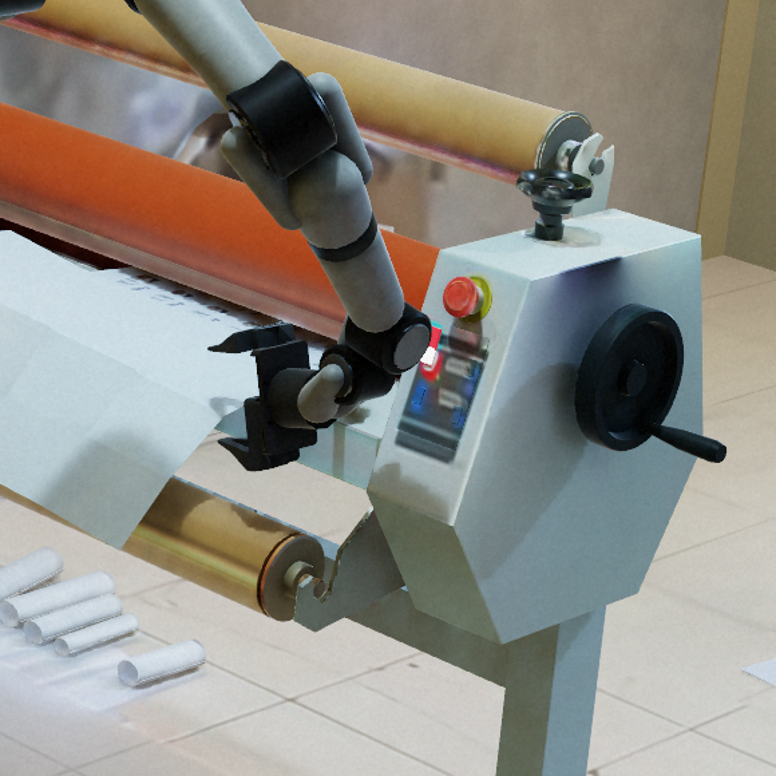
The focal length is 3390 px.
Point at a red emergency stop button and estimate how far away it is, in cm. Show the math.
Position in the image: (463, 296)
Edges: (460, 277), (460, 317)
Size in the image = 317 - 277 = 40 px
Actual size: about 3.8 cm
Depth = focal length * actual size / size in the image = 3390 * 3.8 / 40 = 322.1 cm
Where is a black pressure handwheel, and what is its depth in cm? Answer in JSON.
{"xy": [549, 190], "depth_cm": 327.2}
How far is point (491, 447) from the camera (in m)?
3.20
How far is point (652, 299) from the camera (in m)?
3.33
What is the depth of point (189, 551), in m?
3.30
